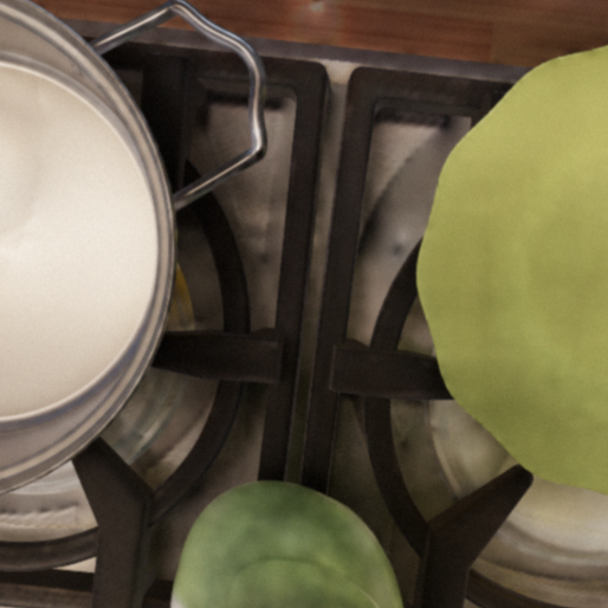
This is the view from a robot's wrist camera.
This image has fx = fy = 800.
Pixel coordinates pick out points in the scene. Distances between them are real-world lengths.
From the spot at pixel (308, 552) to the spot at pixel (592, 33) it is 6 inches.
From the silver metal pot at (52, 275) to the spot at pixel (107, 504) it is 2 inches.
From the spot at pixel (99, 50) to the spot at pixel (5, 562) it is 5 inches.
